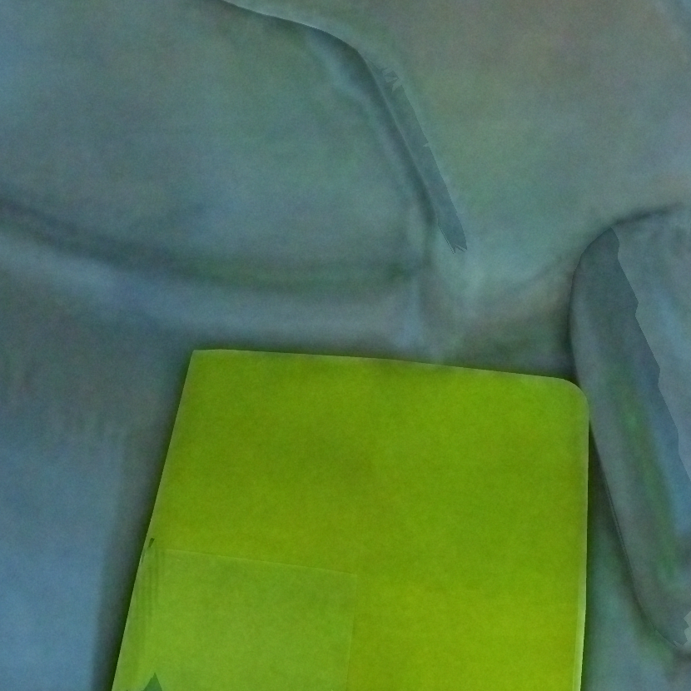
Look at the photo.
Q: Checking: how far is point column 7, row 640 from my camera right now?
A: 12.0 cm.
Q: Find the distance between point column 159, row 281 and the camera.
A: 15.8 cm.
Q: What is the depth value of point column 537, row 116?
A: 11.6 cm.
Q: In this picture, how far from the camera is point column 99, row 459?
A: 14.0 cm.
